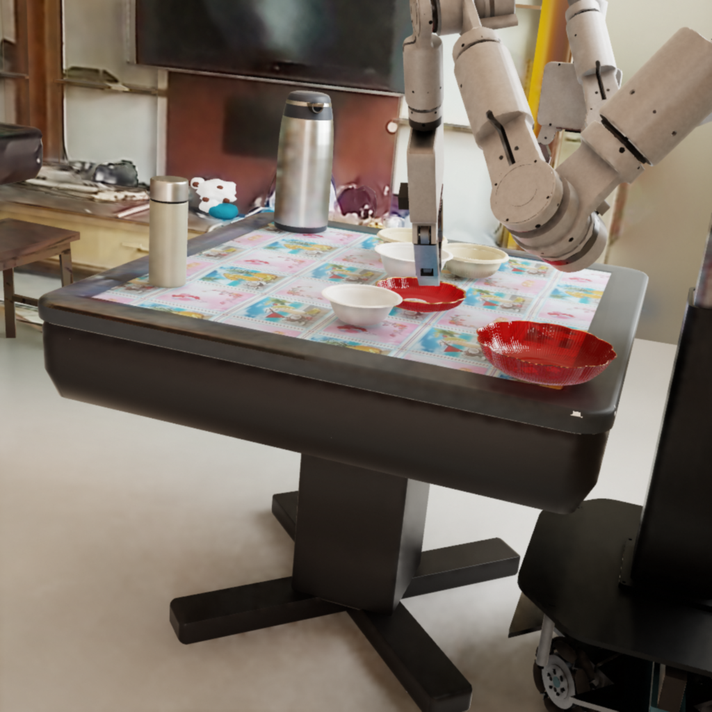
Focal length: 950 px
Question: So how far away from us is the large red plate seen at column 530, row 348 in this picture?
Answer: ~4.9 ft

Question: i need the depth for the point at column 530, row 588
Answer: ~5.5 ft

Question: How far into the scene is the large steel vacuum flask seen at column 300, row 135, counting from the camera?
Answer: ~6.8 ft

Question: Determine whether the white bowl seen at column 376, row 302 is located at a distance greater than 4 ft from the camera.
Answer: yes

